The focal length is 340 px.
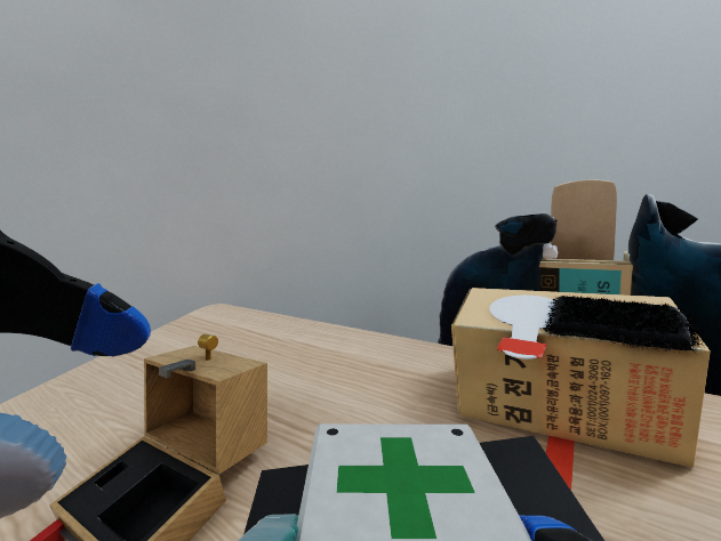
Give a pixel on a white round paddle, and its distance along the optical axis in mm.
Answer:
(526, 347), 266 mm

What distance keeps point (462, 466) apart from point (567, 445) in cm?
27.5

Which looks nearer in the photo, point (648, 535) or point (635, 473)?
point (648, 535)

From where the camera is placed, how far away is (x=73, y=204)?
64.6 cm

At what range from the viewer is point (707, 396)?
333 mm

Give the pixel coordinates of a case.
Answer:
(123, 500)

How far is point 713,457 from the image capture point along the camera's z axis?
0.907 ft

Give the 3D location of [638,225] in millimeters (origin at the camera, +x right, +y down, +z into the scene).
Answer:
(306, -51, 386)

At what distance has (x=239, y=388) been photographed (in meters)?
0.299

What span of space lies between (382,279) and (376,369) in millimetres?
418

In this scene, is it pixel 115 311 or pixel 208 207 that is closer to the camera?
pixel 115 311

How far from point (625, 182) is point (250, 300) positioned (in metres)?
1.037

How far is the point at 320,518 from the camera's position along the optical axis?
0.075 m

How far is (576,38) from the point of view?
0.804 metres

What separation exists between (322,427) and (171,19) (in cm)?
78.7

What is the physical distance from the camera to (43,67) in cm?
57.9

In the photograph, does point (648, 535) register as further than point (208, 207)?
No

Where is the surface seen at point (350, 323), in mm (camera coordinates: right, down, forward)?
(-28, 129, 858)

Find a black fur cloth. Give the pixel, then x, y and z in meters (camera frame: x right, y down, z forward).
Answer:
(638, 325), at (0.201, 0.040, 0.257)

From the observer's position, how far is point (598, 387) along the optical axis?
0.916 ft
